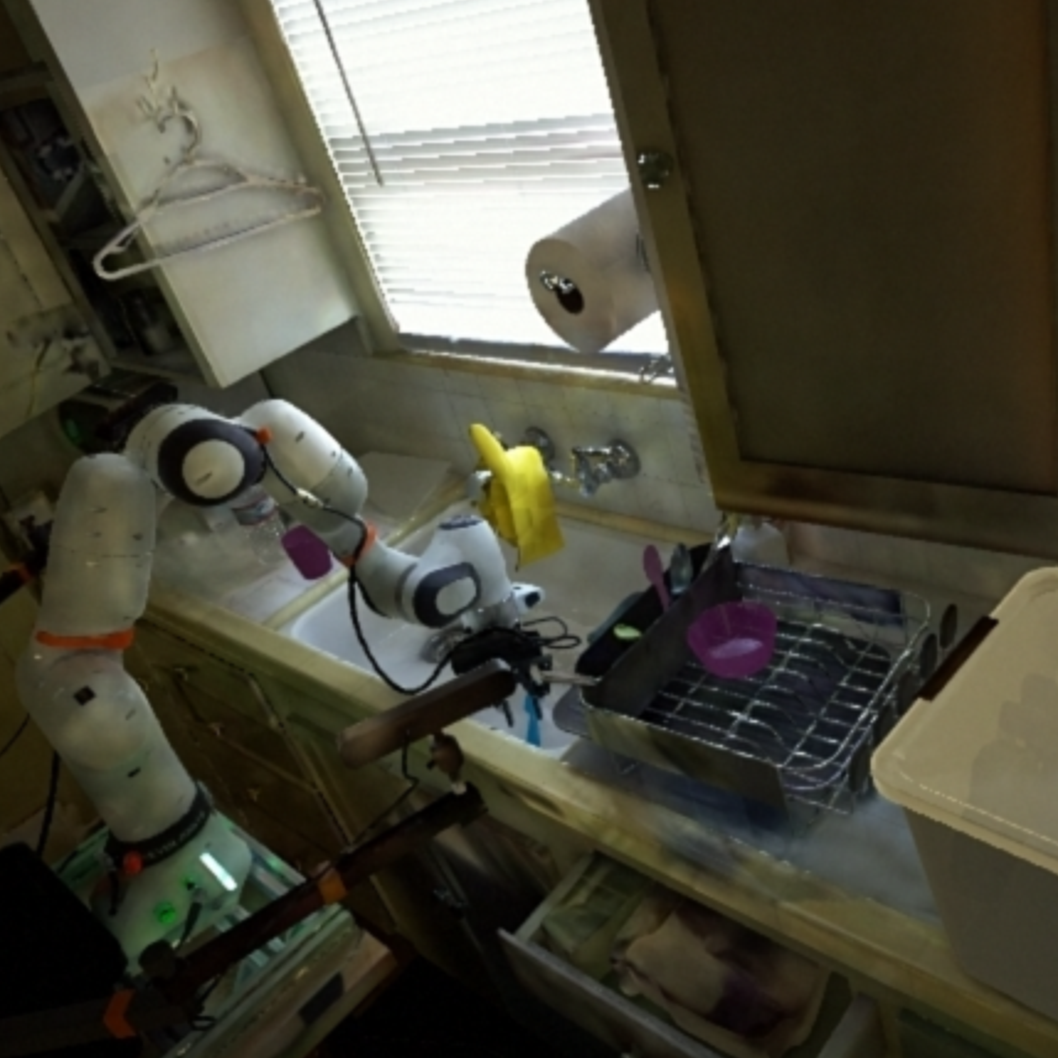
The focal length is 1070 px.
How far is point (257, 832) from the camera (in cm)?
252.6
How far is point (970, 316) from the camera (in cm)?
88.6
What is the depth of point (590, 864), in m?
1.370
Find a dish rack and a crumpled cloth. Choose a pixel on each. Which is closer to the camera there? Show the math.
Dish rack: at (780, 593), depth ≈ 144.1 cm
Crumpled cloth: at (765, 995), depth ≈ 117.3 cm
Depths: 117.3 < 144.1
Closer to the camera: crumpled cloth
